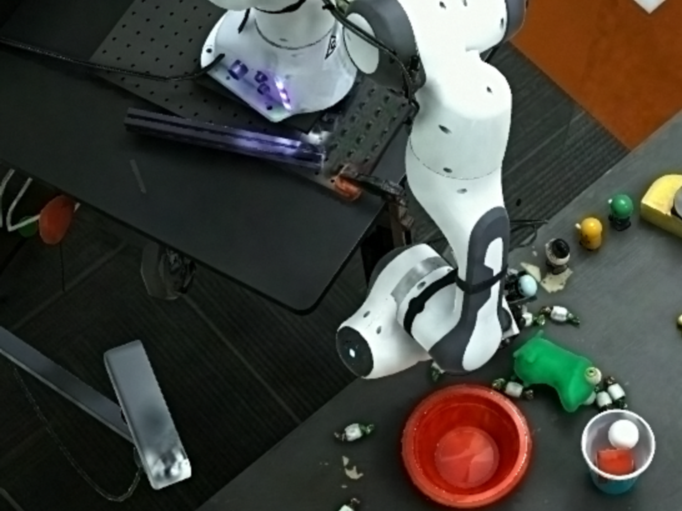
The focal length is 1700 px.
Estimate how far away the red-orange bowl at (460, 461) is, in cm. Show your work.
Physical size ~ 17.7 cm
Opposite edges: (401, 446), (530, 446)
Size in pixels = 530 - 401 = 129 px
Distance from the camera = focal length * physical size / size in pixels = 1700 * 17.7 / 129 = 233.3 cm
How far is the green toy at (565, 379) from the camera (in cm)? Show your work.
Physical size ~ 12.7 cm
Opposite edges: (518, 349), (594, 398)
Size in pixels = sqrt((594 - 518)**2 + (398 - 349)**2) = 90 px
Distance from the camera = focal length * physical size / size in pixels = 1700 * 12.7 / 90 = 239.9 cm
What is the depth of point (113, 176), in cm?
240.9
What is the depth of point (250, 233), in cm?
235.3
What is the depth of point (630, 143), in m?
3.453
